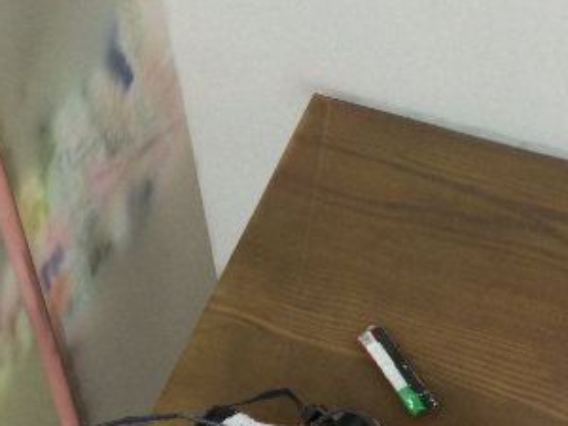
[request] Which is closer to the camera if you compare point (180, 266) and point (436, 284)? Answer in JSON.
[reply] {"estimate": "point (436, 284)"}
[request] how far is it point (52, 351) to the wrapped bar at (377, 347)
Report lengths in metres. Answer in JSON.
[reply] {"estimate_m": 0.46}
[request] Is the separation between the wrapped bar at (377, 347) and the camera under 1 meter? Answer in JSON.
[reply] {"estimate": false}
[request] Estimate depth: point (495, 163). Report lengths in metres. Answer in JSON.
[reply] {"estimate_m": 2.88}
